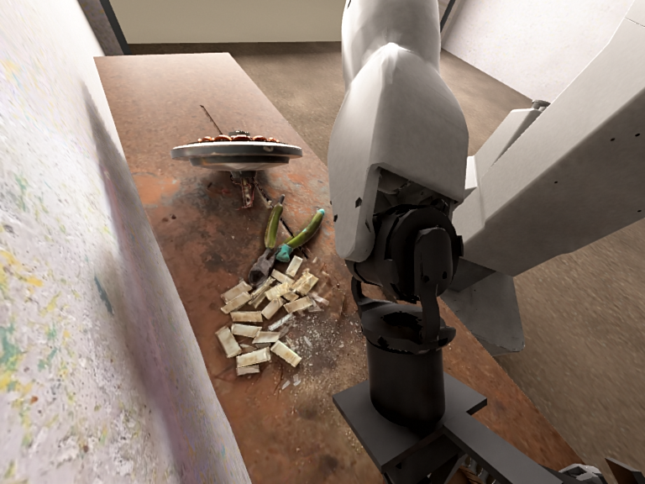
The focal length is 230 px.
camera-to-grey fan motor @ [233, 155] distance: 318 millimetres
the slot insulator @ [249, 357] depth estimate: 290 millimetres
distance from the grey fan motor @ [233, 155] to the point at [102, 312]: 240 millimetres
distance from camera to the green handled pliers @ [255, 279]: 348 millimetres
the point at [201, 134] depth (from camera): 517 millimetres
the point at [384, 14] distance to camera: 201 millimetres
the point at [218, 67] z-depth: 701 millimetres
